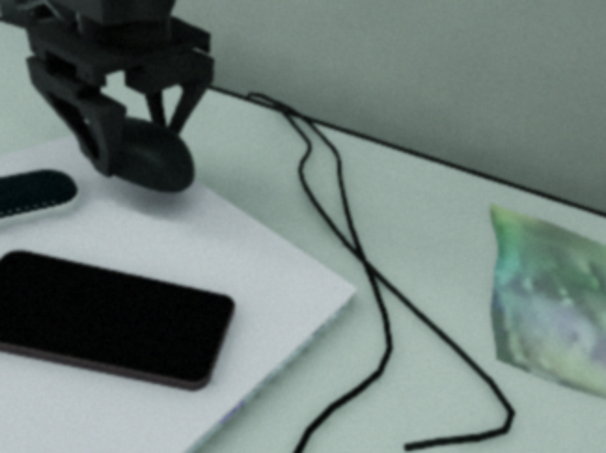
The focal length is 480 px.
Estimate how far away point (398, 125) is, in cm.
203.3
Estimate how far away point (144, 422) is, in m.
0.268
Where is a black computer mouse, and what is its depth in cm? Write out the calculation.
Pixel: (172, 159)
Edge pixels: (149, 190), (165, 127)
Apparent span = sqrt((165 - 149)^2 + (190 - 127)^2) = 65 px
Physical span: about 5.3 cm
Depth = focal length * physical span / apparent span = 480 * 5.3 / 65 = 39.1 cm
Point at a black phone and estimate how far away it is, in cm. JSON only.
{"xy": [97, 330], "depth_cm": 29.4}
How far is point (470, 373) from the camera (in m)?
0.368
